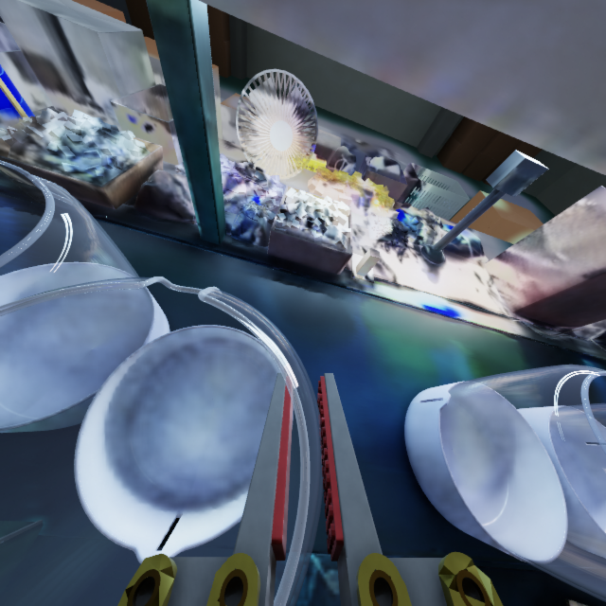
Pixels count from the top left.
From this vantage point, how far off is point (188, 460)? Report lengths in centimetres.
21.3
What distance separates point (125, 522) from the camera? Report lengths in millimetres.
152
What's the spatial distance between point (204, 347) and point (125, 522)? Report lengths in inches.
6.1
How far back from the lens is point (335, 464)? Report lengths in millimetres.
67
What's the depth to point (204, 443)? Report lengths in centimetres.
22.2
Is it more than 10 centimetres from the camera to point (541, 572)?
yep
